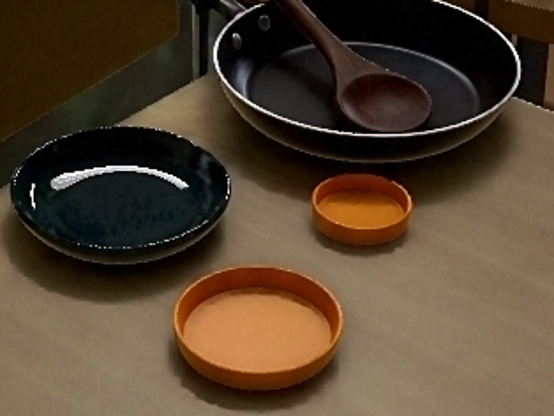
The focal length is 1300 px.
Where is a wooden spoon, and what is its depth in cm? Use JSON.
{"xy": [392, 108], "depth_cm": 86.1}
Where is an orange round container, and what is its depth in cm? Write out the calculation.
Position in the image: (232, 307)
Endpoints: (174, 327), (342, 327)
Span in the image = 342 − 174 = 168 px
Physical span ≈ 8.7 cm
Distance = focal length × physical span / span in the image = 1300 × 8.7 / 168 = 67.3 cm
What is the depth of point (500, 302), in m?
0.720
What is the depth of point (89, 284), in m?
0.725
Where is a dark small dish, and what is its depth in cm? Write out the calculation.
Position in the image: (119, 189)
Endpoints: (11, 195), (230, 195)
Span in the image = 230 − 11 = 219 px
Physical span ≈ 12.8 cm
Distance = focal length × physical span / span in the image = 1300 × 12.8 / 219 = 76.0 cm
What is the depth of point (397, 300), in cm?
71.9
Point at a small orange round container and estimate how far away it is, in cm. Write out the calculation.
Position in the image: (367, 205)
Endpoints: (312, 208), (410, 208)
Span in the image = 410 − 312 = 98 px
Physical span ≈ 6.0 cm
Distance = focal length × physical span / span in the image = 1300 × 6.0 / 98 = 79.6 cm
